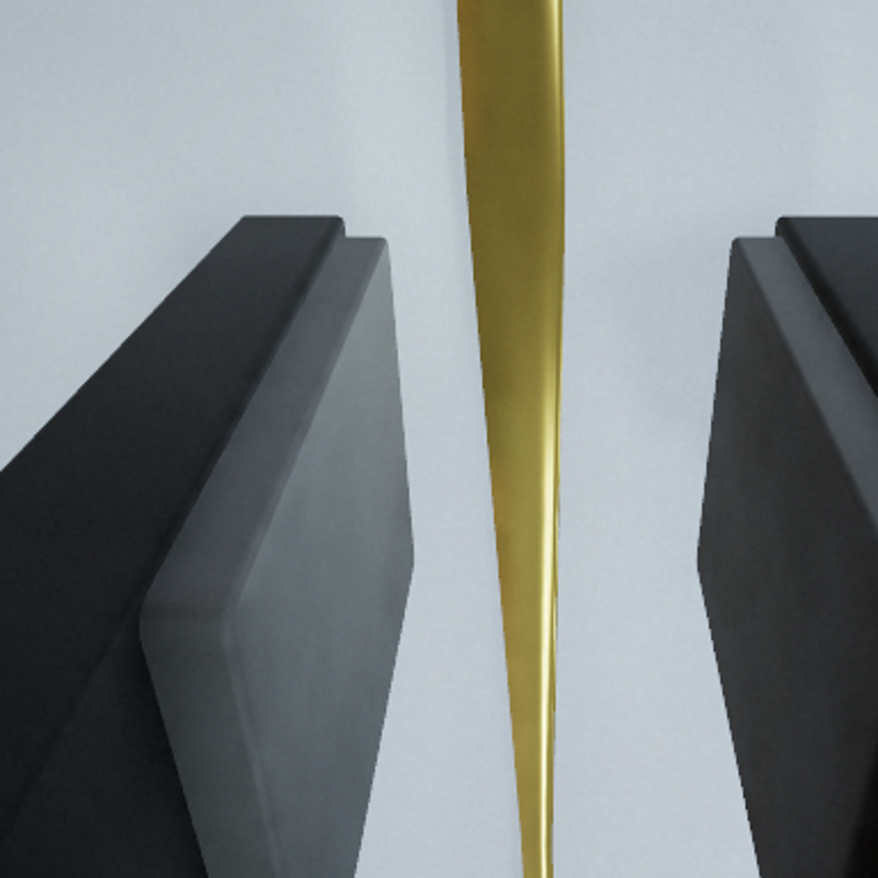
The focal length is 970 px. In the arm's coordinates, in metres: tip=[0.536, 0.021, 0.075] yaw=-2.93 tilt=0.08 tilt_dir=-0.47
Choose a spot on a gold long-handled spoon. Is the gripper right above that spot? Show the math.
Gold long-handled spoon: at (515, 373)
Spot straight below the gripper: (561, 376)
Gap right in the image ≈ -0.003 m
Gap up in the image ≈ 0.001 m
Image right, in the arm's axes = (cos(yaw), sin(yaw)) = (cos(-2.93), sin(-2.93)) = (-0.978, -0.210)
Image up, in the arm's axes = (-sin(yaw), cos(yaw)) = (0.210, -0.978)
Move = gap right * image right + gap up * image up = -0.003 * (-0.978, -0.210) + 0.001 * (0.210, -0.978) = (0.003, 0.000) m
Target = tip + move = (0.536, 0.021) + (0.003, 0.000) = (0.539, 0.021) m
Length of the move = sqrt(0.003^2 + 0.000^2) = 0.003 m
Lined up (within 0.02 m)? 0.003 < 0.02, so yes
